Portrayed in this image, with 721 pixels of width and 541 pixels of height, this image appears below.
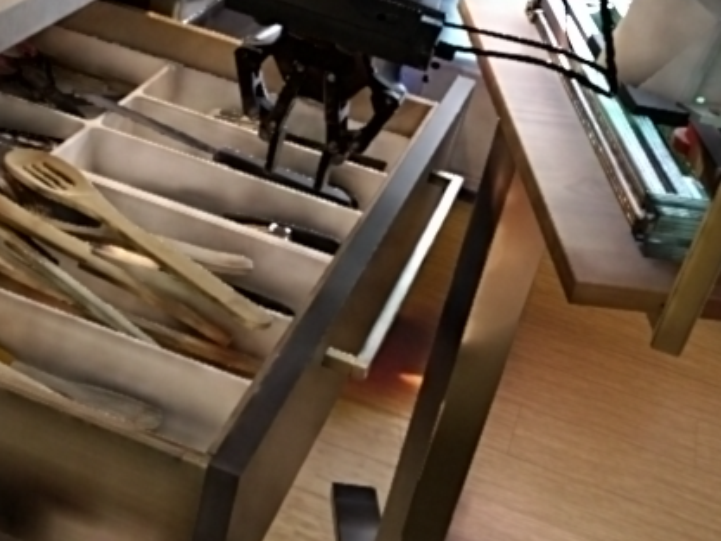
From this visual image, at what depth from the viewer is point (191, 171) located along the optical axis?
3.426 feet

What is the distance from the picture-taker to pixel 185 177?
1048 millimetres

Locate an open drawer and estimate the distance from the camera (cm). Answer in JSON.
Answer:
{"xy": [192, 509], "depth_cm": 65.8}

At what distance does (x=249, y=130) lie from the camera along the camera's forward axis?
1.12 metres

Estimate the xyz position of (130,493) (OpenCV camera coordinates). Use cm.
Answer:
(-13.7, 13.3, 66.7)

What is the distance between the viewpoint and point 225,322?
2.860 feet

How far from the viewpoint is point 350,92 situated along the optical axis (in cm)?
88.7

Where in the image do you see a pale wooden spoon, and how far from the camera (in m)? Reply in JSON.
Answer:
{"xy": [38, 258], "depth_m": 0.842}

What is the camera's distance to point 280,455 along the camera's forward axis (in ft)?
2.39

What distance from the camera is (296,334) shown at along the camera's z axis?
72.8cm

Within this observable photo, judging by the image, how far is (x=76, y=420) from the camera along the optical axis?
65.2 centimetres

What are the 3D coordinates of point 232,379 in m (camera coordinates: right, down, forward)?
(-0.089, 0.075, 0.780)

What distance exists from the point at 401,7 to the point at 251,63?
15.7 centimetres
